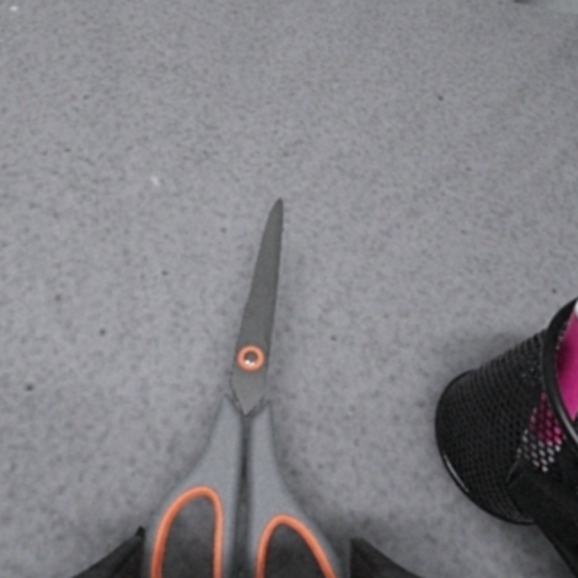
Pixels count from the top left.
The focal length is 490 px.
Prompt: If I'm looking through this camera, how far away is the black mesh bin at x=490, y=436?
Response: Looks like 24.1 centimetres.

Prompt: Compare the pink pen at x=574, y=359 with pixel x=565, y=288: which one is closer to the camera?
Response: It looks like the pink pen at x=574, y=359 is nearer.

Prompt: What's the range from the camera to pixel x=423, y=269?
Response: 34.0 centimetres.

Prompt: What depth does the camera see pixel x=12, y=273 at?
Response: It's about 27.1 centimetres away.

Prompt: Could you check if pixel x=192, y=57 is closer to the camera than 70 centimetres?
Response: Yes

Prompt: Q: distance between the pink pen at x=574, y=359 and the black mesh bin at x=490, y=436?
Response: Straight line: 5.7 centimetres.

